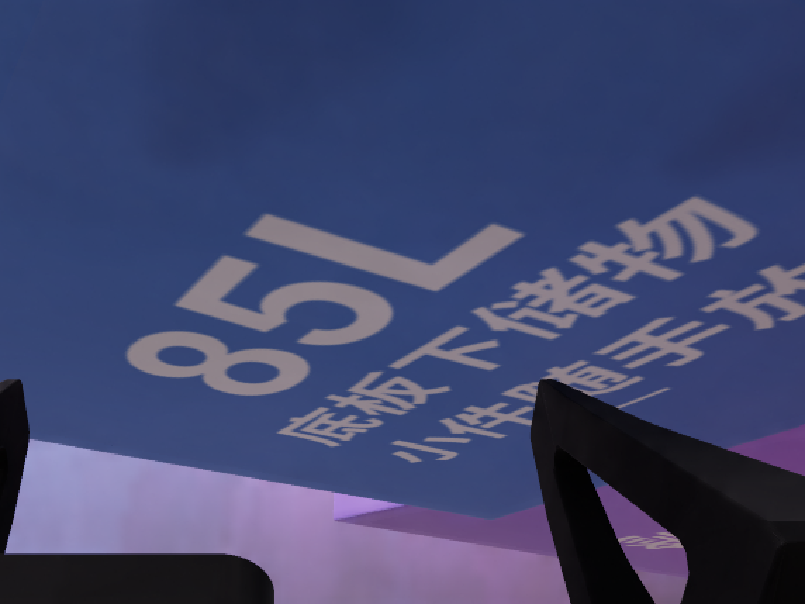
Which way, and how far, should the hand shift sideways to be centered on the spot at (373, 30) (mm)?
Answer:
right 15 millimetres
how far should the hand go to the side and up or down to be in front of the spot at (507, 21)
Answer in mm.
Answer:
right 37 millimetres and up 73 millimetres
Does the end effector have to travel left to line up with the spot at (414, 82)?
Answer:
nope
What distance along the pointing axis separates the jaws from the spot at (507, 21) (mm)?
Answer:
6 millimetres
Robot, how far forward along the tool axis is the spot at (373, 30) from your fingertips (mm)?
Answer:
8 millimetres
